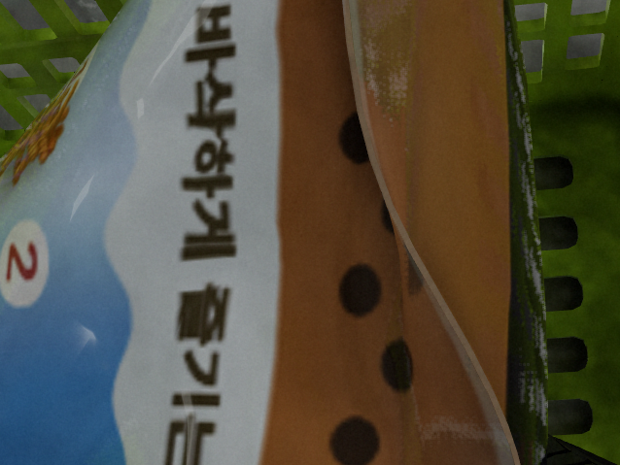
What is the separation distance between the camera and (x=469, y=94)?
12.0 cm

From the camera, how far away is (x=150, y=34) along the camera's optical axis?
13.0 centimetres

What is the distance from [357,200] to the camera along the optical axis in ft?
0.384

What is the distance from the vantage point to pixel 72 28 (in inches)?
9.79

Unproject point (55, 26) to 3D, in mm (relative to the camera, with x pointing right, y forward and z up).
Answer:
(-50, 248, 40)

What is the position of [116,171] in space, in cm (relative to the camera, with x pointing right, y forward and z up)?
(-2.0, 13.0, 0.6)

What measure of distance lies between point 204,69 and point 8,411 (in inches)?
1.73

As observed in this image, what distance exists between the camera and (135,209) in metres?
0.128

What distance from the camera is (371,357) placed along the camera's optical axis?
0.374ft

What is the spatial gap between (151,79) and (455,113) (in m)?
0.032

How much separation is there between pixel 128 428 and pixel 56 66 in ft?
0.685

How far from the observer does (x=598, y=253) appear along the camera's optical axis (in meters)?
0.288

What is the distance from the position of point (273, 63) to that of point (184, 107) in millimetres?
11

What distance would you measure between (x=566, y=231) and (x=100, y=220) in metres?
0.184

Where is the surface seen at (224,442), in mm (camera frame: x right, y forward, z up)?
(-8, 118, -20)

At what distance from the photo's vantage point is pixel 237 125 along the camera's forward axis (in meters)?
0.124

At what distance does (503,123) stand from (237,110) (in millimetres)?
26

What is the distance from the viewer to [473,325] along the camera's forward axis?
4.68 inches
